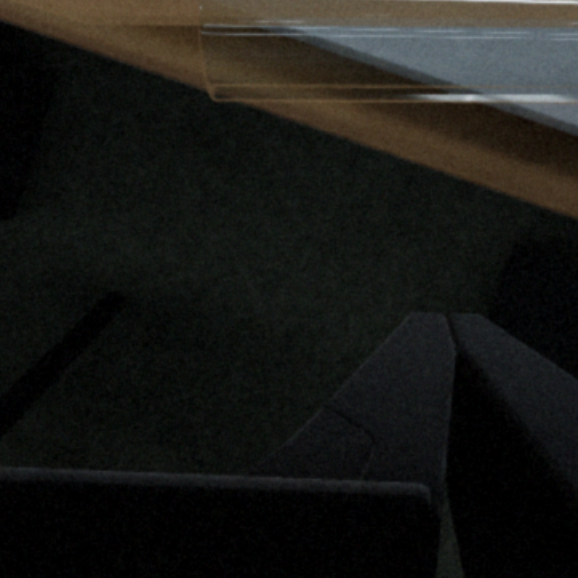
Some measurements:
> Say the depth of the spot at 377,503. Measure in inches.
1.4 inches
> Say the depth of the spot at 260,218. Measure in inches.
35.6 inches
> Say the depth of the spot at 276,188. Measure in inches.
35.4 inches
> Say the depth of the spot at 87,128. Measure in inches.
35.5 inches
> Say the depth of the spot at 16,284. Measure in inches.
36.5 inches
> Say the depth of the spot at 481,212. Measure in inches.
35.0 inches
> In this picture, how far from the camera is the spot at 353,228 in inches?
35.4 inches
